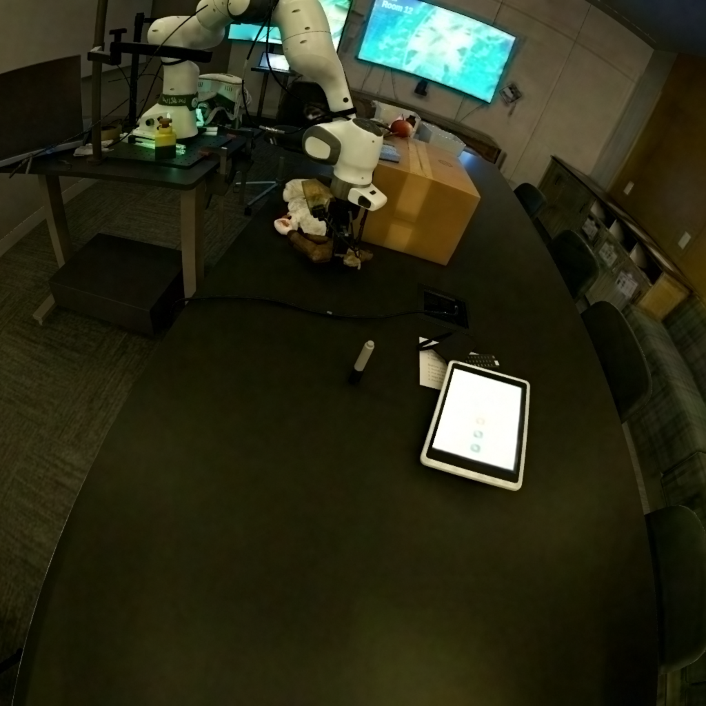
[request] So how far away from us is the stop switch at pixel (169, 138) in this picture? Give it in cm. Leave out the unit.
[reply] 79.4
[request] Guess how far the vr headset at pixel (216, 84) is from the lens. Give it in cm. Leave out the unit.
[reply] 91.0
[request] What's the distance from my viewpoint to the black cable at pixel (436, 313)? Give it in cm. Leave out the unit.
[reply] 85.4
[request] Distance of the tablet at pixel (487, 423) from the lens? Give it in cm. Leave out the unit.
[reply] 65.4
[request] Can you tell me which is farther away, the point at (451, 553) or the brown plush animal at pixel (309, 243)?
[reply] brown plush animal at pixel (309, 243)
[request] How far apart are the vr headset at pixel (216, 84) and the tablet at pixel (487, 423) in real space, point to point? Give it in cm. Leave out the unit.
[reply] 126.9
